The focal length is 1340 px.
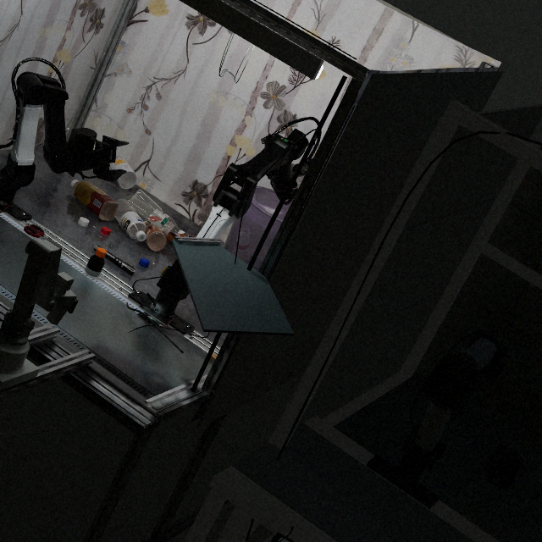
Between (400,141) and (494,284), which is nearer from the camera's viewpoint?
(400,141)

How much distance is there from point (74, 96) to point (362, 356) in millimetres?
1540

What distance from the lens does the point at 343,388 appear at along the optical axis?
146.82 inches

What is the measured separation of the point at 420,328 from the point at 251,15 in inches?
52.88

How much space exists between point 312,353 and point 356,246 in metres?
0.416

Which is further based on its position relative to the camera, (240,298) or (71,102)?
(71,102)

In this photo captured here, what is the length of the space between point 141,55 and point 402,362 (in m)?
1.381

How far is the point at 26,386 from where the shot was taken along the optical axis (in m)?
3.057

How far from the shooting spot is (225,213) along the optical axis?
3.715m

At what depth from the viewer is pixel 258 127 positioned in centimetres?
443.4

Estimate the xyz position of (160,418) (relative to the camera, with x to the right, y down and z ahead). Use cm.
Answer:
(-26.6, 35.6, 322.6)

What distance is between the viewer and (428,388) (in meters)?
3.245

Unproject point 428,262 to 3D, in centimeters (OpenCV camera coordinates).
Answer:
(44.1, -2.3, 375.5)

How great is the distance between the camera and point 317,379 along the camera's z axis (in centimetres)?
324.5

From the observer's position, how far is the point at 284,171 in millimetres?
3951

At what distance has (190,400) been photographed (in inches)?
131.84

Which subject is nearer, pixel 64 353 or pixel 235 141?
pixel 64 353

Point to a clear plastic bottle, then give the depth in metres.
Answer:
[130,215], 4.148 metres
